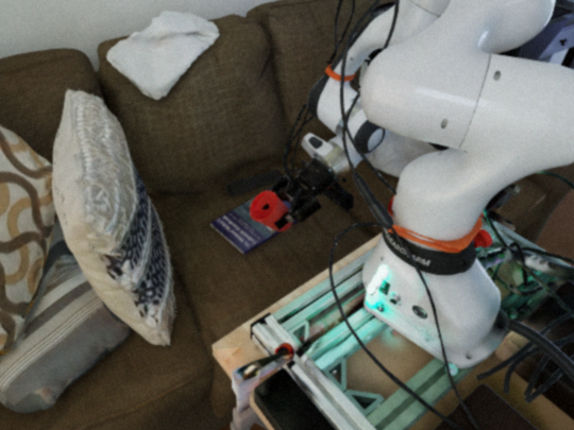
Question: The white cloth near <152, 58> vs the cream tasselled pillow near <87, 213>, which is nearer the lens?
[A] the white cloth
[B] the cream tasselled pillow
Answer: B

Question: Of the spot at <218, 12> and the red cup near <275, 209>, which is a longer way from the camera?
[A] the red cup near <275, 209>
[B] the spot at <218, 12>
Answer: B

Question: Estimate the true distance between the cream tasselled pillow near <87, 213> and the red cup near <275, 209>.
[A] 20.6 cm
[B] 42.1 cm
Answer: B

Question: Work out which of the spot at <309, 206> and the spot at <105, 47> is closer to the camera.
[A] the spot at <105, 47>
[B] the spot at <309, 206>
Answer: B

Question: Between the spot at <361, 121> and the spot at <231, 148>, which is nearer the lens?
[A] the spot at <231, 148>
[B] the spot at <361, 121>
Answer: B

